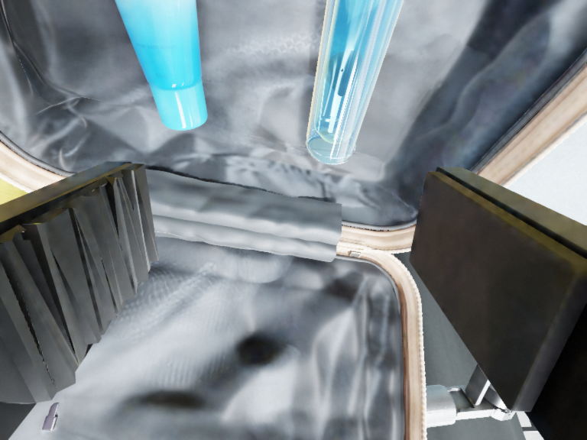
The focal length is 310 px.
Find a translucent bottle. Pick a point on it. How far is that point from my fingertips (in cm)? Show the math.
Where the fingertips would meet: at (285, 216), depth ≈ 8.3 cm
Translucent bottle: at (364, 49), depth ≈ 15.0 cm
Forward = object depth − fingertip depth = 15.0 − 8.3 = 6.7 cm
Right of the fingertips ≈ 3.7 cm
Down from the fingertips ≈ -8.3 cm
Straight-line distance = √(forward² + right² + down²) = √(6.7² + 3.7² + (-8.3)²) = 11.3 cm
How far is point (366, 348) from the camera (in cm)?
23.1
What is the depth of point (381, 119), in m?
0.22
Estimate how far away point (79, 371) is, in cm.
19.4
